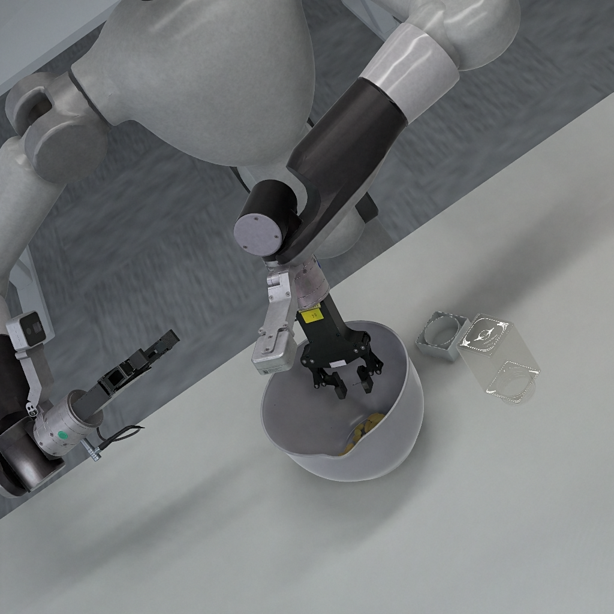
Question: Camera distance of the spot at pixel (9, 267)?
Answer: Relative to the camera, the spot at pixel (9, 267) sits at a depth of 1.66 metres.

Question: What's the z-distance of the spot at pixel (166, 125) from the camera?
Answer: From the look of it, the spot at pixel (166, 125) is 1.53 metres from the camera.

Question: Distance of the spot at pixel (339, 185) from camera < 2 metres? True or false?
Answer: True

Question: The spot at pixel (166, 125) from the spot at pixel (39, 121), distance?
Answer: Straight-line distance, the spot at pixel (166, 125) to the spot at pixel (39, 121): 0.17 metres.

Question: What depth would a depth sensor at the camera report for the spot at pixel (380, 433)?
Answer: In camera coordinates, the spot at pixel (380, 433) has a depth of 1.36 metres.

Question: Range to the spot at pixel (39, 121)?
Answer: The distance from the camera to the spot at pixel (39, 121) is 1.51 metres.

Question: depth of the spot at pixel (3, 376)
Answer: From the viewpoint of this photo, the spot at pixel (3, 376) is 1.55 metres away.

